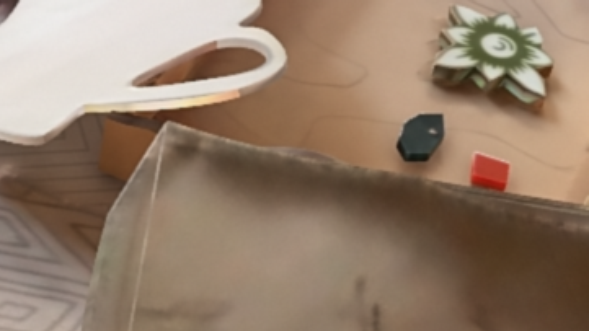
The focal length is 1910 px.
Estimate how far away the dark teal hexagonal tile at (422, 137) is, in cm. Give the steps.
Actual size ~ 2.0 cm
Opposite edges: (398, 137), (443, 137)
Apparent size = 443 - 398 = 45 px
Depth = focal length * actual size / apparent size = 1910 * 2.0 / 45 = 84.9 cm
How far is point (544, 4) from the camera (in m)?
0.896
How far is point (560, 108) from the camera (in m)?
0.844
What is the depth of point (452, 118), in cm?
83.1
